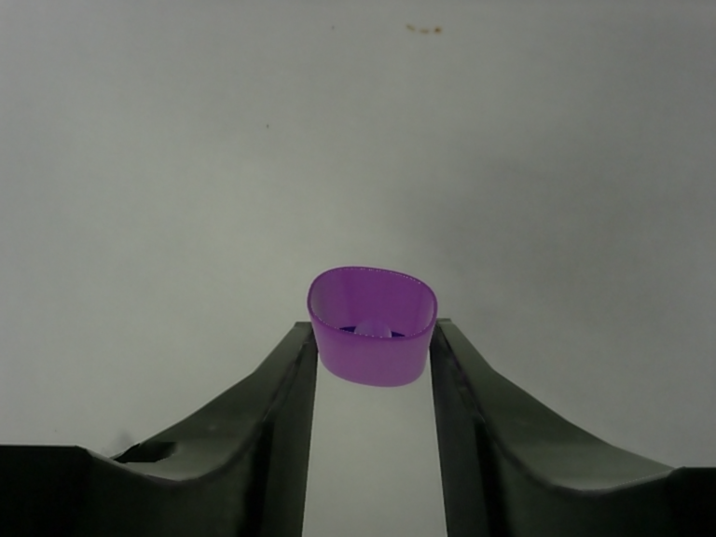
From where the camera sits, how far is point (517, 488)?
0.228 feet

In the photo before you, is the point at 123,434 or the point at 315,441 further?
the point at 123,434

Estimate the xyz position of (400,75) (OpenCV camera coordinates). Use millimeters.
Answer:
(14, -64, 204)

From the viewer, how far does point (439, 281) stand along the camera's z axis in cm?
20.8

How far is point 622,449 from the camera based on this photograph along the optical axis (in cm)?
7.4

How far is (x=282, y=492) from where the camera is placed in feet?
0.32

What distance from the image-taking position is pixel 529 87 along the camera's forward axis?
0.18 metres

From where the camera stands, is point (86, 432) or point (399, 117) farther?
point (86, 432)

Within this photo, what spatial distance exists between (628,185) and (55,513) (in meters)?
0.16

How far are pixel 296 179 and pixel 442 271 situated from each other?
7.1cm

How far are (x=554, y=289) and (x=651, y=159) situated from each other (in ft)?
0.15

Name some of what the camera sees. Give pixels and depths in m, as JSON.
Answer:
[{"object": "purple pen cap", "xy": [378, 317], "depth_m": 0.149}]

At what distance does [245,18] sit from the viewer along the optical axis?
0.24 m

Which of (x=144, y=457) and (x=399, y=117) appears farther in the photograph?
(x=399, y=117)

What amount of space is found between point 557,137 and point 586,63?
0.02 meters

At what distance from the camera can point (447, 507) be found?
0.12 metres

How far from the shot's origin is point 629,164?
0.17 metres

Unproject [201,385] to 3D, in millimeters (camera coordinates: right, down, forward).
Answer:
(-76, 57, 299)
